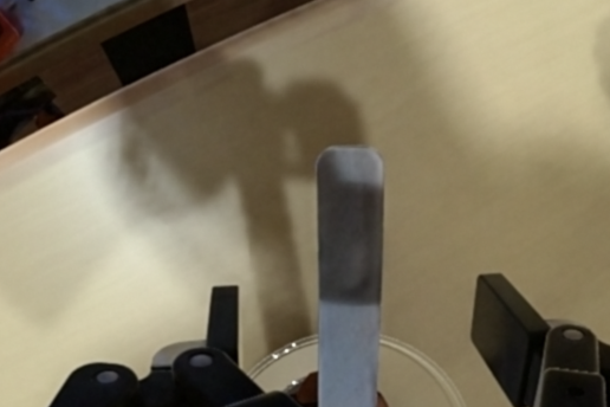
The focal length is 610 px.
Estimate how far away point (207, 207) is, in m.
0.27
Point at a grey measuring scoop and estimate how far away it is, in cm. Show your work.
Pixel: (339, 324)
Edge pixels: (318, 296), (381, 296)
Size in pixels = 381 - 318 = 63 px
Physical size ≈ 2.0 cm
Depth = focal length * physical size / size in pixels = 610 * 2.0 / 63 = 19.4 cm
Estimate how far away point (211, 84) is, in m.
0.28
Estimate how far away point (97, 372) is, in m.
0.11
